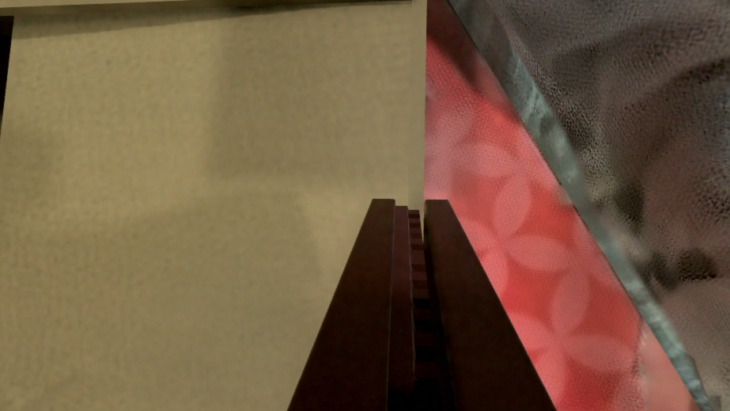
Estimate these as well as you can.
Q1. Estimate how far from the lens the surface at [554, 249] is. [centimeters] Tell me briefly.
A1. Estimated at 35.8 centimeters.

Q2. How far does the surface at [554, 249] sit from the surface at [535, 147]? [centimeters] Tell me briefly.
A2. Around 8.4 centimeters, point to point.

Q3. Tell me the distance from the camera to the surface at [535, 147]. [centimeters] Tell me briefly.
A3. It's roughly 36.9 centimeters from the lens.

